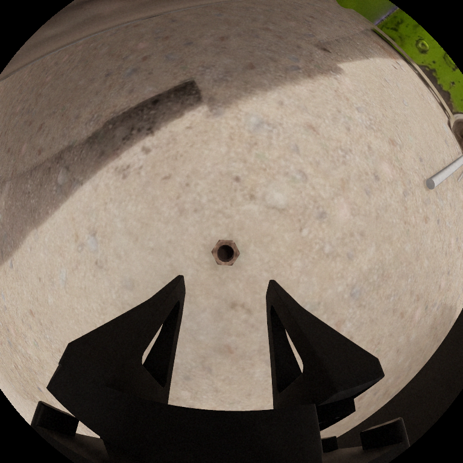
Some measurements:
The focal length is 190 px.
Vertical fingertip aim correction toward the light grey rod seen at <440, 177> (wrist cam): up
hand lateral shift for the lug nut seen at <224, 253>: left by 0.3 cm
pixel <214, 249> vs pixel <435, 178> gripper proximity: pixel <214, 249>
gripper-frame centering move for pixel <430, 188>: right by 27.3 cm, up by 5.6 cm
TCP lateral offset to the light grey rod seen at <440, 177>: right by 29.4 cm
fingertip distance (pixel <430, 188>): 29.2 cm
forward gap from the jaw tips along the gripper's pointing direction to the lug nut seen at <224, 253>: 4.4 cm
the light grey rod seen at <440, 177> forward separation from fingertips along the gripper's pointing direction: 8.8 cm
